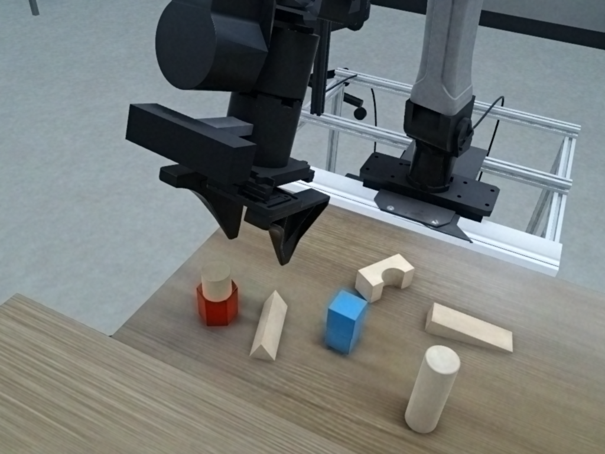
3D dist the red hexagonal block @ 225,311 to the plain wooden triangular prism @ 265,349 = 6cm.
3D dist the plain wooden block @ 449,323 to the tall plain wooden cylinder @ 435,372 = 15cm.
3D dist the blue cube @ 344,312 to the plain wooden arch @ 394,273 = 12cm.
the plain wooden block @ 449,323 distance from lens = 57cm.
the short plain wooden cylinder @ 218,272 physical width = 3cm.
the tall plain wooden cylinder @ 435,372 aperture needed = 3cm.
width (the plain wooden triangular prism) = 3cm.
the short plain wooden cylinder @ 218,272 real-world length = 4cm.
